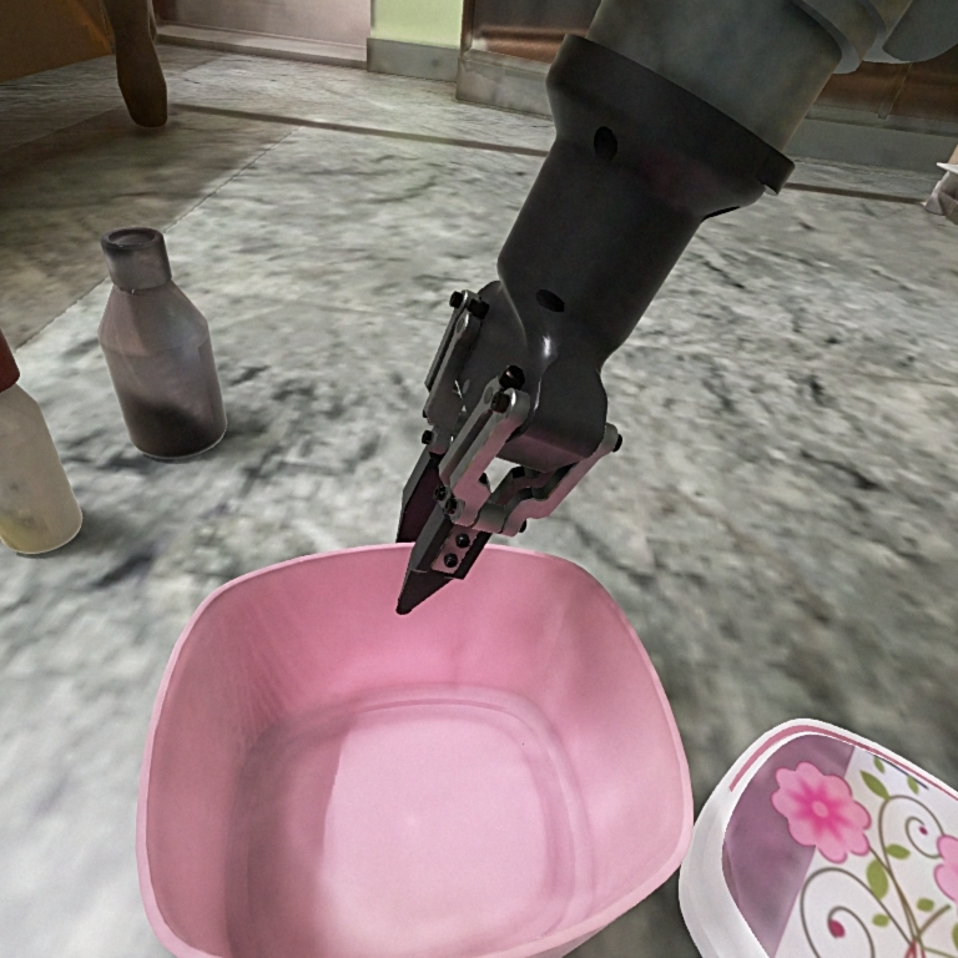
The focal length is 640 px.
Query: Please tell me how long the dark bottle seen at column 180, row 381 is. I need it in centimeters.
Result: 11.5
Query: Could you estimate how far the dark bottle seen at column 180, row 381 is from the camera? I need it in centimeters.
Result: 40.7
